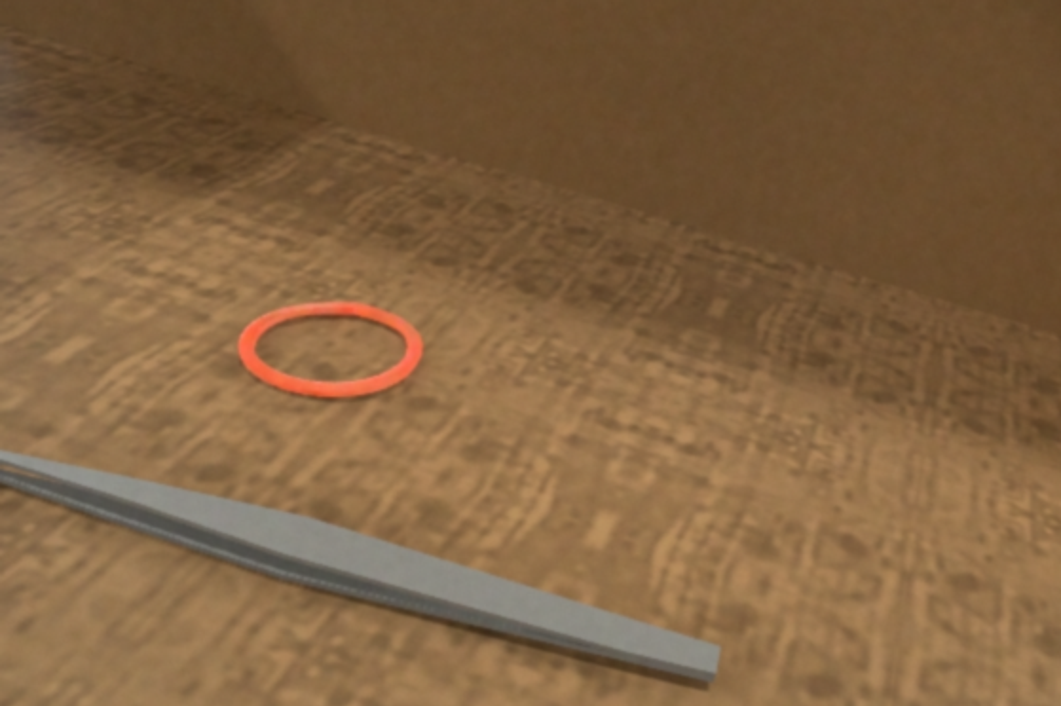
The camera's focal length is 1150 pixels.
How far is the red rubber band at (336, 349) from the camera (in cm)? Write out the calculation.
Actual span ≈ 3.3 cm
Opposite edges: (239, 349), (420, 349)
Span in pixels = 420 - 239 = 181 px
Distance = focal length * actual span / span in pixels = 1150 * 3.3 / 181 = 21.0 cm
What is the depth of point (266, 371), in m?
0.204
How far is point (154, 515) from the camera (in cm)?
17.0
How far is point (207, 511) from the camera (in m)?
0.167
